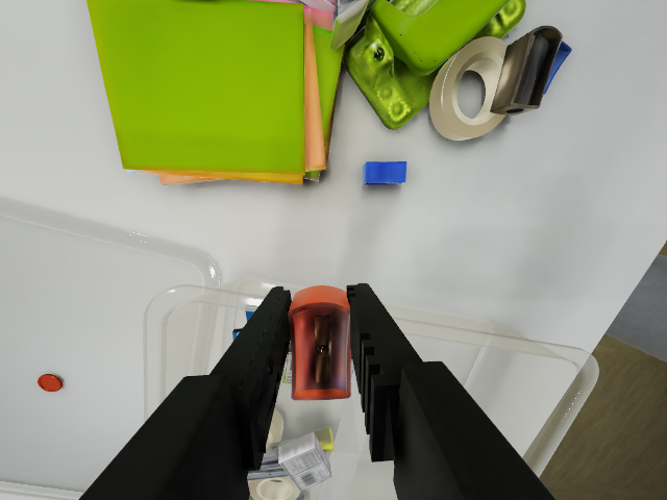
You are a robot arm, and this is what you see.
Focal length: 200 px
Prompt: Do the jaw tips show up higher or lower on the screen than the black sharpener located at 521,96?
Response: Lower

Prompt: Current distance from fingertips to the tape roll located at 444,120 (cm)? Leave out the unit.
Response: 13.0

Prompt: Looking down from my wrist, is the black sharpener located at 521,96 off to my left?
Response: No

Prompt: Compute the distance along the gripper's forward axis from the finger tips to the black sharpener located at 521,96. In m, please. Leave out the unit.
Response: 0.058

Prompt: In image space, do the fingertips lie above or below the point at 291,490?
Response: Above

